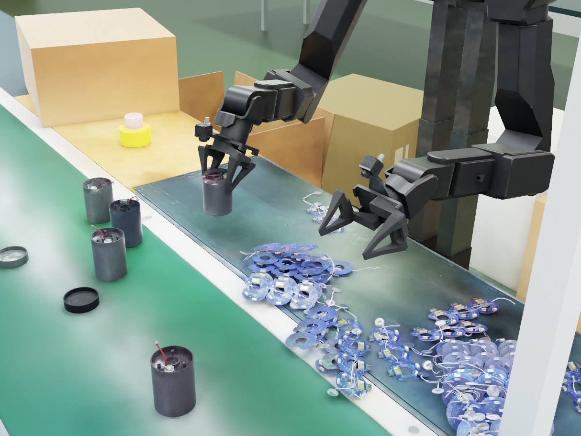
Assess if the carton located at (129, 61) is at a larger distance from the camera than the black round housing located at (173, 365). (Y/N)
Y
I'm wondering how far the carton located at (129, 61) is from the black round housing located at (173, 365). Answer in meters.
about 1.23 metres
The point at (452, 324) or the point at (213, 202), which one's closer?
the point at (452, 324)
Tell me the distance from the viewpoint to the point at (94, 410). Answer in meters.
about 1.00 metres
